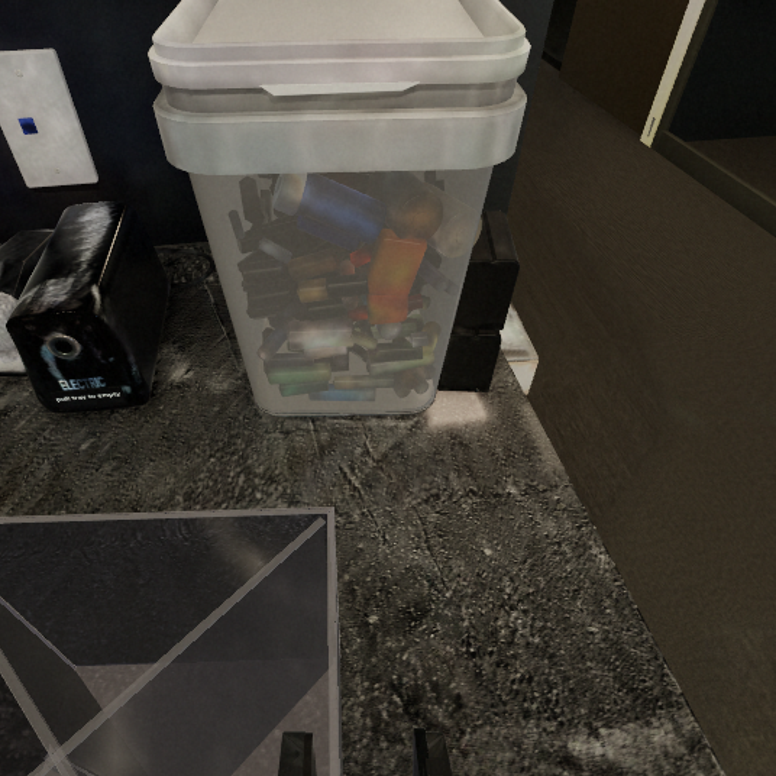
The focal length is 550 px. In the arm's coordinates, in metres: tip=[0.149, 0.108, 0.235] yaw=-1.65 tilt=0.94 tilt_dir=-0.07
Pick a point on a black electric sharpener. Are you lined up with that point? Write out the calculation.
Black electric sharpener: at (91, 271)
Going straight down, the gripper lands: below the image
Offset right in the image ≈ -0.189 m
Offset up in the image ≈ 0.326 m
Image right, in the arm's axes = (cos(yaw), sin(yaw)) = (cos(-1.65), sin(-1.65)) = (-0.079, -0.997)
Image up, in the arm's axes = (-sin(yaw), cos(yaw)) = (0.997, -0.079)
Move = offset right × image right + offset up × image up = -0.189 × (-0.079, -0.997) + 0.326 × (0.997, -0.079) = (0.340, 0.163) m
Goal = tip + move = (0.149, 0.108) + (0.340, 0.163) = (0.489, 0.271) m
Distance to move = √(0.340² + 0.163²) = 0.377 m
Lined up (within 0.02 m)? 0.377 ≥ 0.02, so no
